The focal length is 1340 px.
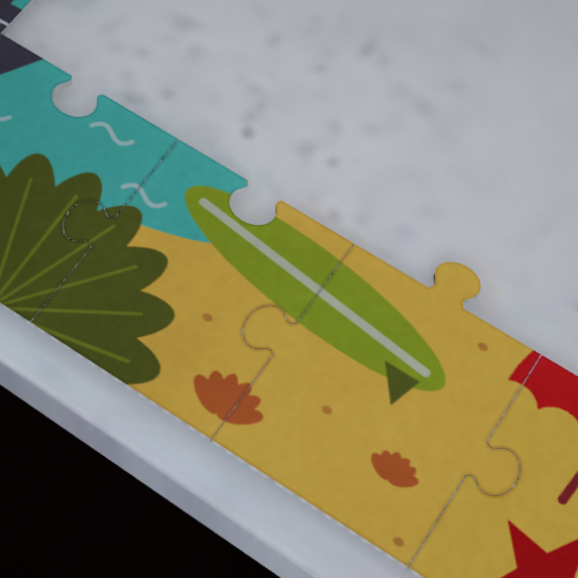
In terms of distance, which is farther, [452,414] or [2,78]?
[2,78]

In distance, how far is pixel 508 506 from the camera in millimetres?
291

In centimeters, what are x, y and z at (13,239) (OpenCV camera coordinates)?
(-6.5, -1.2, 31.4)

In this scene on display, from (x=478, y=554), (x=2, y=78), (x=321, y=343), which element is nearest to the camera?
(x=478, y=554)

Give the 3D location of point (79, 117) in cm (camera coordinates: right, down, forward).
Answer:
(-5.2, -4.2, 33.0)

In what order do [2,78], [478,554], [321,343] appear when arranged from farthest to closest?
[2,78] → [321,343] → [478,554]

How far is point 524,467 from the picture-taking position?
295mm

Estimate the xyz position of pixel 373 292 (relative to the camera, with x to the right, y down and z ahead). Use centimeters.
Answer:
(2.0, 0.1, 31.3)

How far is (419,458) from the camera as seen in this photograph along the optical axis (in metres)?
0.295

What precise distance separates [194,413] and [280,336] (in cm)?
2.7

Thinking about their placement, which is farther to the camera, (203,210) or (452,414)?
(203,210)

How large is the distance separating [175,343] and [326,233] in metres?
0.046

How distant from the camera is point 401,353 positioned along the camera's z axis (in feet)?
1.004

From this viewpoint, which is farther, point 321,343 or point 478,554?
point 321,343

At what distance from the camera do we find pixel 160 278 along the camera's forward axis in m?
0.311

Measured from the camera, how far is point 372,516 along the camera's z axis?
288 mm

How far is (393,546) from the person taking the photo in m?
0.286

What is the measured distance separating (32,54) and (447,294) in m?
0.120

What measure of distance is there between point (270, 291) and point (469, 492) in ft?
0.212

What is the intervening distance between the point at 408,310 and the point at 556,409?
0.040m

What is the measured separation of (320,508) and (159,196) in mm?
85

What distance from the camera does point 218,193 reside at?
0.322m

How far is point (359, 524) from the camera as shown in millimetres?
288
